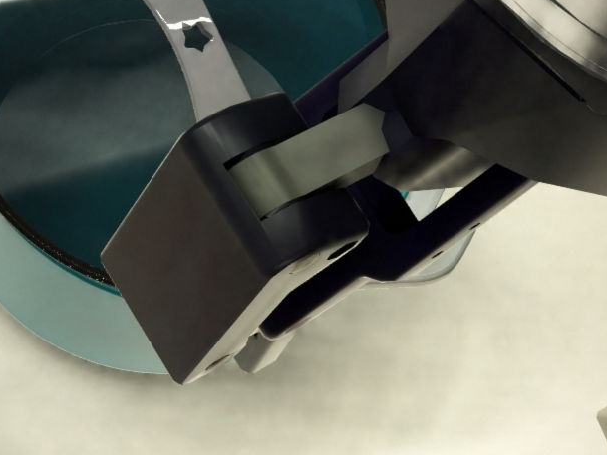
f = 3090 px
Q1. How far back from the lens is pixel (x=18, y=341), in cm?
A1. 76.6

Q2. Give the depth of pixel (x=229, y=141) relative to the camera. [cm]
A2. 47.7

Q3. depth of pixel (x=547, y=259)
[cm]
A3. 79.7

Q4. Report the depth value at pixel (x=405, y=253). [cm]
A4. 51.4

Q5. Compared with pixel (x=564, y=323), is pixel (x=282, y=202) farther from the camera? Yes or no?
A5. no

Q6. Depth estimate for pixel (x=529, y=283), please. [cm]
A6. 79.5

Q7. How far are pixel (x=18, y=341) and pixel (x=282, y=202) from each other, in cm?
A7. 29.9

